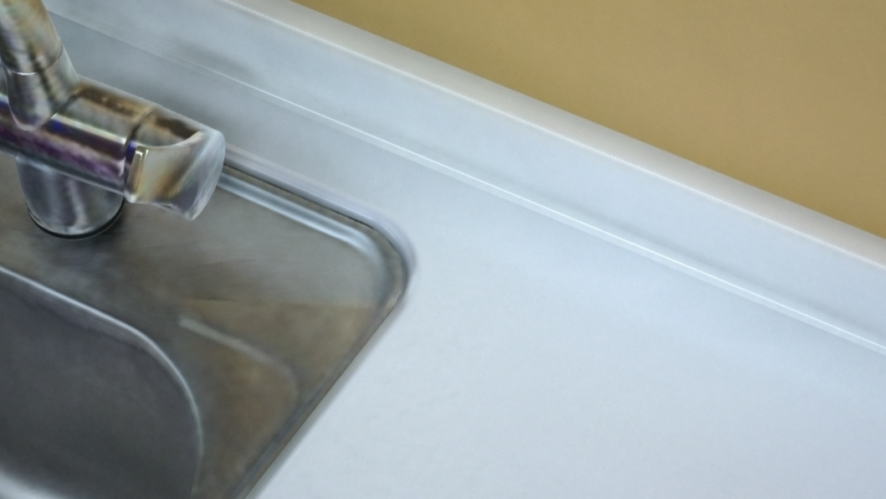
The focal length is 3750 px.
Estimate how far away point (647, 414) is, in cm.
179.7
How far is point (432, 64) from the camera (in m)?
1.881
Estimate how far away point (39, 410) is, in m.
2.006
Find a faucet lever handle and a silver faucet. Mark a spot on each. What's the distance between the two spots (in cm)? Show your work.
Faucet lever handle: at (192, 156), depth ≈ 181.4 cm
Silver faucet: at (56, 125), depth ≈ 186.2 cm
Offset in the image plane ≈ 7.1 cm
Depth offset = 186.2 - 181.4 = 4.8 cm
Total distance = sqrt(offset in the image plane^2 + depth offset^2) = sqrt(7.1^2 + 4.8^2) = 8.6 cm
